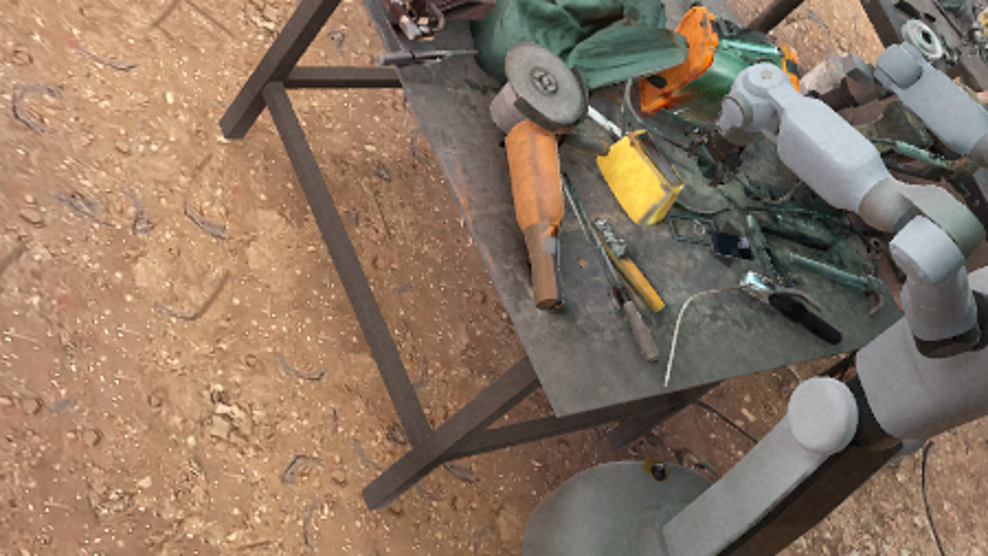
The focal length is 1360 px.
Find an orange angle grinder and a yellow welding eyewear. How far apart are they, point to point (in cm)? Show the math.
Orange angle grinder: at (545, 124), depth ≈ 239.5 cm
Yellow welding eyewear: at (648, 172), depth ≈ 255.3 cm
Difference in the image plane ≈ 21.5 cm
Depth difference = 255.3 - 239.5 = 15.8 cm
Distance = √(difference in the image plane² + depth difference²) = √(21.5² + 15.8²) = 26.7 cm
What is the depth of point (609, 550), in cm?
287.5
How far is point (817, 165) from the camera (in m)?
1.987
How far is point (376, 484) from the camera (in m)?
2.862
